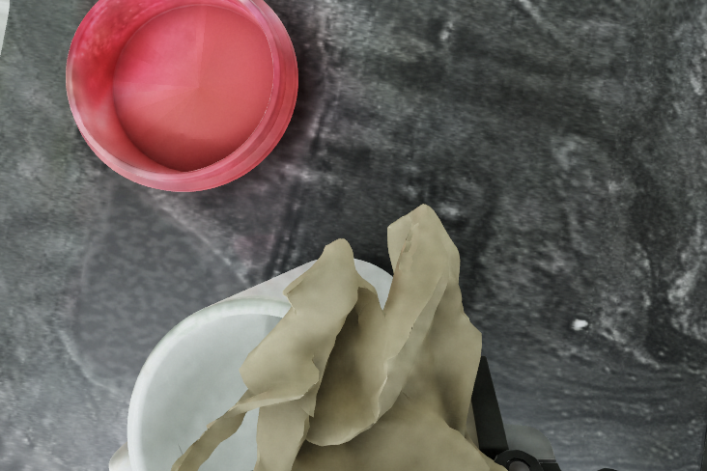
[INFO] lateral move to align with the red lid at (x=204, y=105): left: 0.100 m
[INFO] the red lid at (x=204, y=105) along-axis offset from fingertips: 0.094 m
